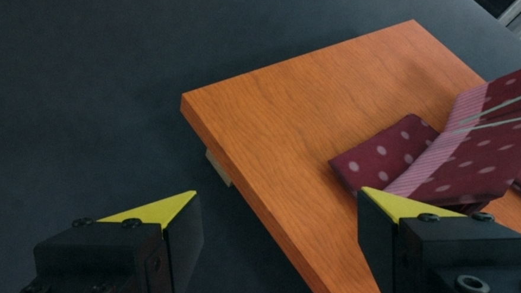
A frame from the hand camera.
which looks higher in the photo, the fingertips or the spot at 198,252 the fingertips
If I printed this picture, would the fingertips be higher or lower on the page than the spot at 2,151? lower
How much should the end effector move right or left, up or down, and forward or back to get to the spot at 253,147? 1.7 centimeters to the left / 0.3 centimeters up / 12.8 centimeters forward
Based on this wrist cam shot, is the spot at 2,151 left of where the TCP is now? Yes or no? yes
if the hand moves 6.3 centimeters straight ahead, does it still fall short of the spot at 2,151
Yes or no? yes
